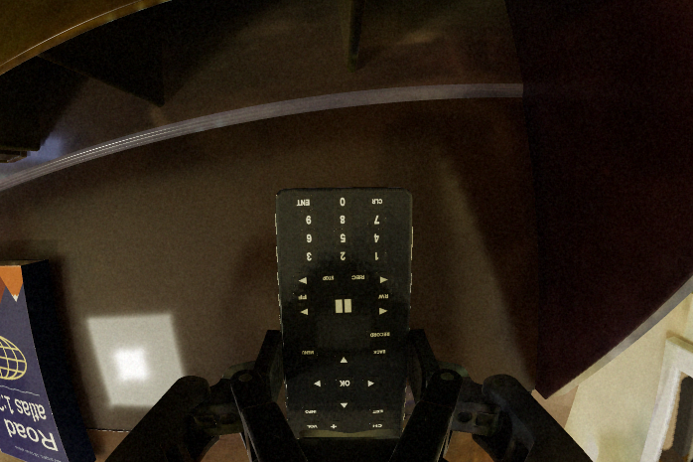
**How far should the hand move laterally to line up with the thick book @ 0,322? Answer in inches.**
11.0 in to the left

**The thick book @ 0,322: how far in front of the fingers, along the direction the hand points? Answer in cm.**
approx. 3.7 cm

